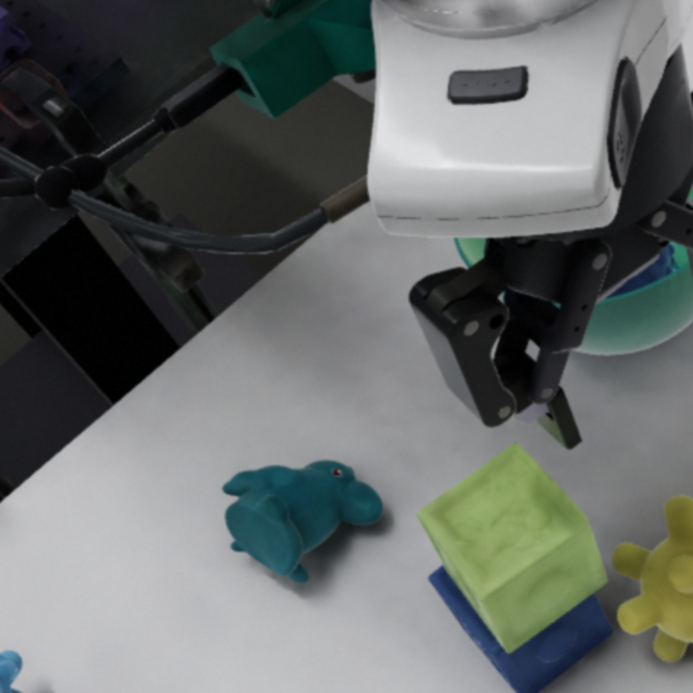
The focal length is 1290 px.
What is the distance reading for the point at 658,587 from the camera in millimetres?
544

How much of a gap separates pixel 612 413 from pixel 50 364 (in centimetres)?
114.4

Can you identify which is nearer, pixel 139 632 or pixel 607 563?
pixel 607 563

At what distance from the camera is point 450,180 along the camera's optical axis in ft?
1.076

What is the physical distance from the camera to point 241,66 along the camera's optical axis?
421 mm

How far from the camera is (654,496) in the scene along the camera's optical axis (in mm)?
630

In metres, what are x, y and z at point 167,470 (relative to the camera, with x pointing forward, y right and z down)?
(0.762, -0.105, 0.073)

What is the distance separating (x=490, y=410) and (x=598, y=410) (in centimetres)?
23.6

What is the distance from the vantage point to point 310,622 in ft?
2.165

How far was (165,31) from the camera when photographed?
843 mm

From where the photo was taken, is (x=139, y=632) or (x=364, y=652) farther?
(x=139, y=632)

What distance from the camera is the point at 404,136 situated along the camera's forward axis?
0.338 meters

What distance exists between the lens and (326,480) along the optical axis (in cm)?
67.2

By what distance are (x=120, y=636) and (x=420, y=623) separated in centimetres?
17.3

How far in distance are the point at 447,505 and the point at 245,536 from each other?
0.522 ft

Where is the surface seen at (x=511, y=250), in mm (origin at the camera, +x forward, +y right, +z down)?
(423, 54, -31)

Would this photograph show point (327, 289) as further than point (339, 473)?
Yes
